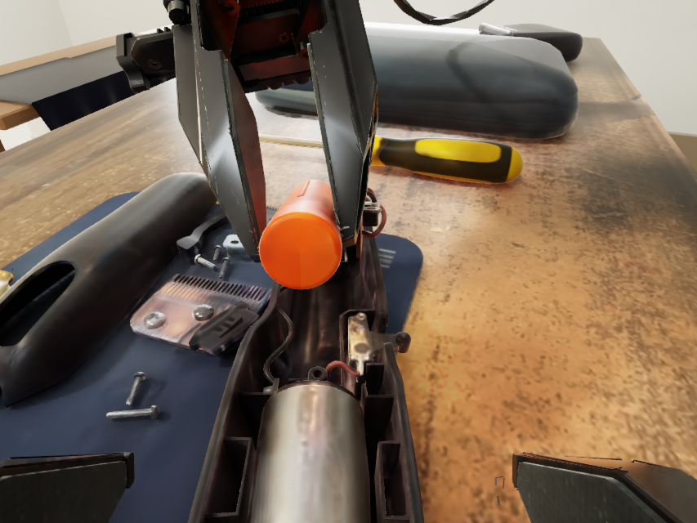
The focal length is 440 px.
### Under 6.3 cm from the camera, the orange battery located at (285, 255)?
No.

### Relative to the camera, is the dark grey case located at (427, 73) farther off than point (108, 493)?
Yes.

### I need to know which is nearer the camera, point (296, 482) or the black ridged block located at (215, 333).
Point (296, 482).

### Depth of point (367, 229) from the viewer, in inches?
6.9 in.

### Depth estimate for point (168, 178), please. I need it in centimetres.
23.9 cm.

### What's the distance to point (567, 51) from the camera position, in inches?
20.4 in.

